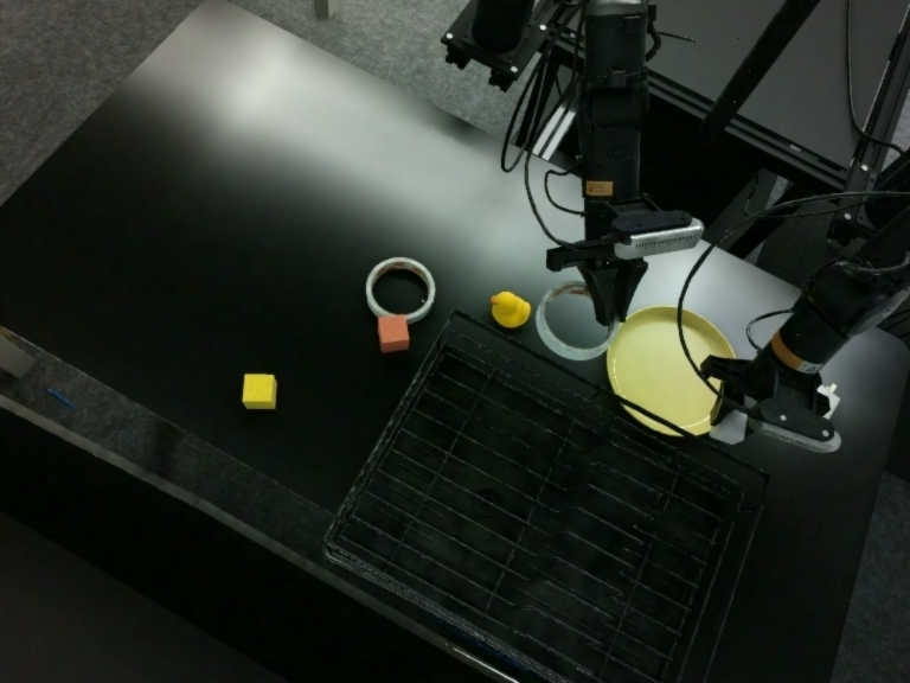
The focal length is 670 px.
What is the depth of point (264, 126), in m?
0.982
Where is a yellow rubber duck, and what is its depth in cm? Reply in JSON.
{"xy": [514, 317], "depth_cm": 89.3}
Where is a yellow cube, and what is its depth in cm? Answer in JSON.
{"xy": [264, 384], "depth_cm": 80.7}
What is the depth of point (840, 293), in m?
0.626
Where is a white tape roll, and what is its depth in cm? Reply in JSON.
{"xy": [414, 268], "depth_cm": 91.2}
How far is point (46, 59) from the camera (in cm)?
177.3
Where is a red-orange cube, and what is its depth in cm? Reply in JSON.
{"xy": [386, 329], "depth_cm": 84.9}
